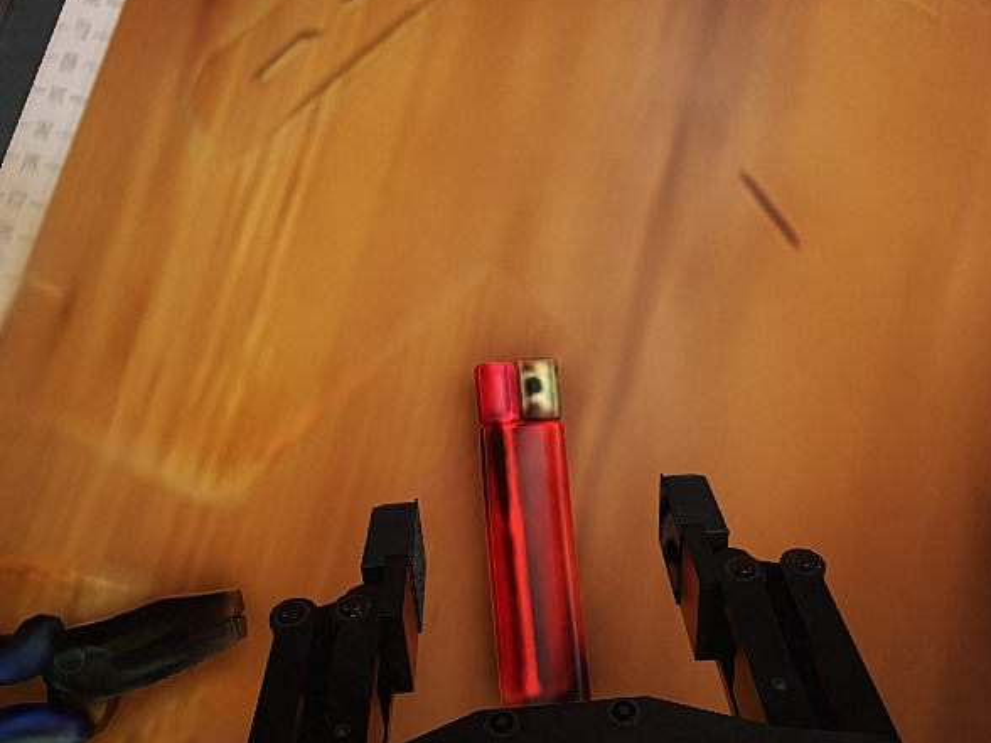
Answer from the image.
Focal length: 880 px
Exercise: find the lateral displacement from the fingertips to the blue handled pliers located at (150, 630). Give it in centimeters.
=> 9 centimeters to the left.
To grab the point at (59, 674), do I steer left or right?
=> Left.
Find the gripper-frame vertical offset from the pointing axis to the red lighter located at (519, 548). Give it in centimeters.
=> 3 centimeters down.
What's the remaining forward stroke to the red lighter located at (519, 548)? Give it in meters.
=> 0.02 meters.
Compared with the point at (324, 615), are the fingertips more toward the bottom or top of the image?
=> Top.
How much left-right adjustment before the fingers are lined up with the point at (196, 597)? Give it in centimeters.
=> 8 centimeters to the left.
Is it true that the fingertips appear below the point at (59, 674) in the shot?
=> Nope.
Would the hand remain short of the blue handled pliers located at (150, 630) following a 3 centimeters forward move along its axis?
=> Nope.
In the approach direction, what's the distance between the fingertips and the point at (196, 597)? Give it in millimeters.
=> 21 millimeters.
